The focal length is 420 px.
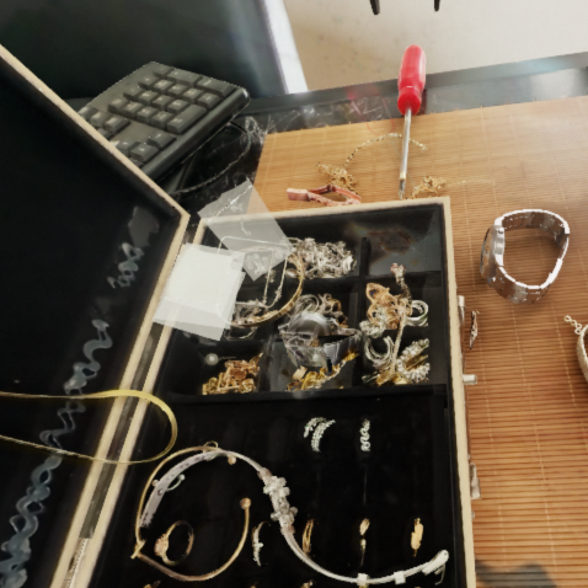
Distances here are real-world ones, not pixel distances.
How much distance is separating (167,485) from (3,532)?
6.3 centimetres

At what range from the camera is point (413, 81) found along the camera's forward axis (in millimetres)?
409

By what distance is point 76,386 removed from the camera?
252mm

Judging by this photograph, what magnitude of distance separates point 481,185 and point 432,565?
288 mm

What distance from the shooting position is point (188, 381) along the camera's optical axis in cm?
28.2

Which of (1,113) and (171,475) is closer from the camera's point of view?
(171,475)

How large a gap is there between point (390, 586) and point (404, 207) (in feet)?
0.744

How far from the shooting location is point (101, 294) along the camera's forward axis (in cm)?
28.2

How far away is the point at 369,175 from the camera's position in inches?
14.92

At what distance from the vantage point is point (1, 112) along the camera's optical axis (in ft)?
0.909

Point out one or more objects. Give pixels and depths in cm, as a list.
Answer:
- clear zip bags (250, 231): 31.4 cm
- metal wristwatch (555, 226): 26.5 cm
- red handled screwdriver (409, 65): 42.6 cm

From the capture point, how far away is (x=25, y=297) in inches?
9.89

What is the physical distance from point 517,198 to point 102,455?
0.321 metres

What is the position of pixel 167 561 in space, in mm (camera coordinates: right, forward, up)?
(-51, 191, -123)

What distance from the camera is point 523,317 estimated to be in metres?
0.241

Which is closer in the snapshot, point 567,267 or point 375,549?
point 375,549

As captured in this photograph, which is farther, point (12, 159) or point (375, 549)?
point (12, 159)

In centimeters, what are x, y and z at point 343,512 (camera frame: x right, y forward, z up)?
(2.7, 18.7, -10.8)
